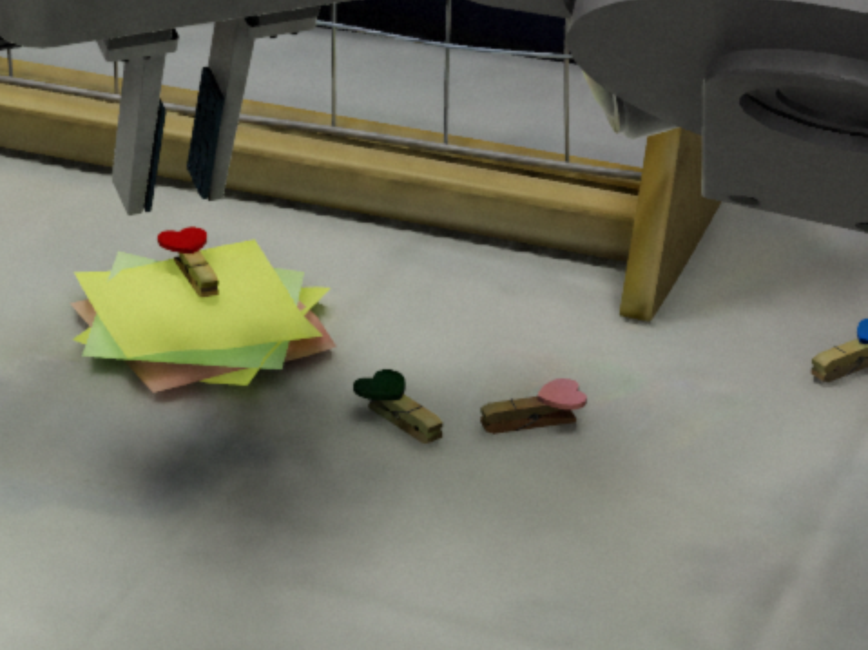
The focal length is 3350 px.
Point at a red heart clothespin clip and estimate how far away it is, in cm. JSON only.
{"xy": [196, 239], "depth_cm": 132.5}
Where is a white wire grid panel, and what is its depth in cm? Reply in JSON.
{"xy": [457, 149], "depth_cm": 137.6}
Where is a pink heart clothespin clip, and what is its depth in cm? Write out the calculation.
Pixel: (524, 415)
Opposite edges: (481, 412), (586, 397)
Apparent span = √((586 − 481)² + (412 − 397)²) = 106 px
Actual span ≈ 3.9 cm
Depth = focal length × actual span ÷ apparent span = 3350 × 3.9 ÷ 106 = 123.3 cm
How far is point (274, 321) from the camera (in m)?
1.292
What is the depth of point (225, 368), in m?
1.270
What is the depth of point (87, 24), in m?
1.145
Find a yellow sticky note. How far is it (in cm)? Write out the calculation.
Pixel: (240, 312)
Opposite edges: (97, 314), (286, 288)
Apparent span = √((286 − 97)² + (314 − 288)²) = 191 px
Actual span ≈ 7.6 cm
Depth = focal length × actual span ÷ apparent span = 3350 × 7.6 ÷ 191 = 133.3 cm
